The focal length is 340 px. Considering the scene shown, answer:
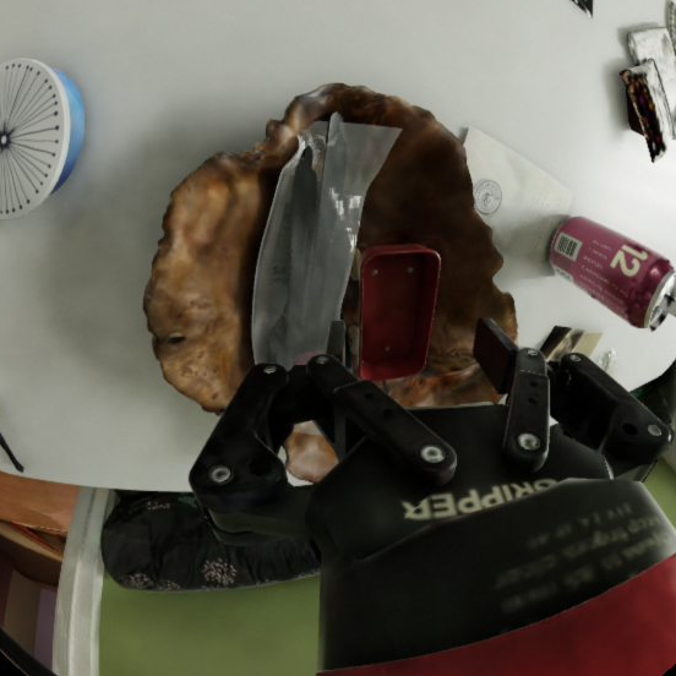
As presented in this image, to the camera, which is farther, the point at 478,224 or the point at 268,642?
the point at 268,642

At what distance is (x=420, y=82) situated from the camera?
0.561 feet

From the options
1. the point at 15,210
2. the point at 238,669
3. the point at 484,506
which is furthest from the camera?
the point at 238,669

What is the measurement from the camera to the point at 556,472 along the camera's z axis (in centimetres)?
6.8

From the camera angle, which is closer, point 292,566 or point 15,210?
point 15,210

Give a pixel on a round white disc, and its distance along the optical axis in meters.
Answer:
(1, 156), 0.107 meters

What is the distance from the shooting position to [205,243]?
0.557ft

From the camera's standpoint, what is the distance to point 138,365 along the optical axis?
24.8cm

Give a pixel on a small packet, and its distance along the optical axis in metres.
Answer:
[643, 105], 0.171 metres

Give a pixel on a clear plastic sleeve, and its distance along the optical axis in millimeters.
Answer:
[331,186], 167 millimeters

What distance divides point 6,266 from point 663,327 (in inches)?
37.47

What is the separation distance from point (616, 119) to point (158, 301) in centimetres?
43.0

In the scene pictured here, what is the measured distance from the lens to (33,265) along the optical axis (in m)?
0.18

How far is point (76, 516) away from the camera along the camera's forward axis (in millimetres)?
679

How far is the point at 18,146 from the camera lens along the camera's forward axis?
0.356ft

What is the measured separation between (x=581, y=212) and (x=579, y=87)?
125 millimetres

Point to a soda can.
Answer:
[621, 284]

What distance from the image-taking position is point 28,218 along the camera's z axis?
0.521 ft

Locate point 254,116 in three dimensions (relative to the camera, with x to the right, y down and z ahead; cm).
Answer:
(-5.2, -13.2, 16.7)

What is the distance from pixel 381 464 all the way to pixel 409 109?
0.557ft

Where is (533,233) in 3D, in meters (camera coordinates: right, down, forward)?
(0.175, -0.091, 0.254)
